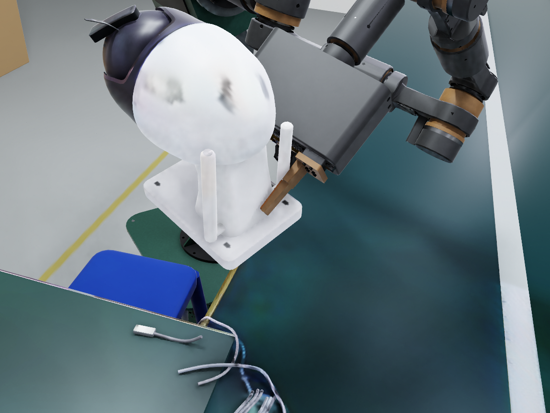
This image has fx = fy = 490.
Where along the depth axis is the surface at 410,329, counting from the camera? Round it. Reply in plain English. 72 cm, roughly.
Of the surface at 353,74 and the surface at 457,395, which one is farther from the camera? Reply in plain English. The surface at 457,395 is more distant.
Guess how far the white cable connector at 151,331 is from the lens. Round it. Reply in plain English. It's 66 cm away.
What depth does the camera see the light grey cables at 184,371 at? Round it. Reply in plain English. 62 cm from the camera.
